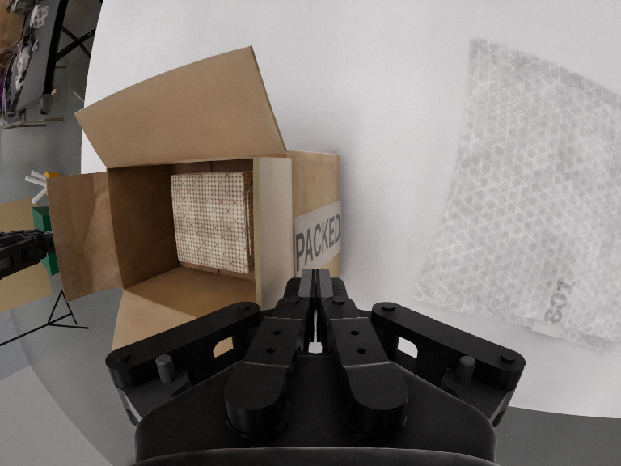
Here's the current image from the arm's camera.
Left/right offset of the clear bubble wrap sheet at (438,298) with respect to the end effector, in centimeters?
11.1 cm to the right

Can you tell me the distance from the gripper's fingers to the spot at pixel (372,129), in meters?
0.167 m

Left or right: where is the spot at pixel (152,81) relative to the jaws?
left

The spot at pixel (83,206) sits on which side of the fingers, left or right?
left

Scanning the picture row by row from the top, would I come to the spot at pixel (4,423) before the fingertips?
no

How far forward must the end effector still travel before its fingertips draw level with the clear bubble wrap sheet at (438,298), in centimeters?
9.2 cm

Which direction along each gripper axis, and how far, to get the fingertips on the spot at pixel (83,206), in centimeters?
24.0 cm to the left, then 3.2 cm up, then 10.9 cm forward

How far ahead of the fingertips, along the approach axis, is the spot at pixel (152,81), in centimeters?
4.3 cm

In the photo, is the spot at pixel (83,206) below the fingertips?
no

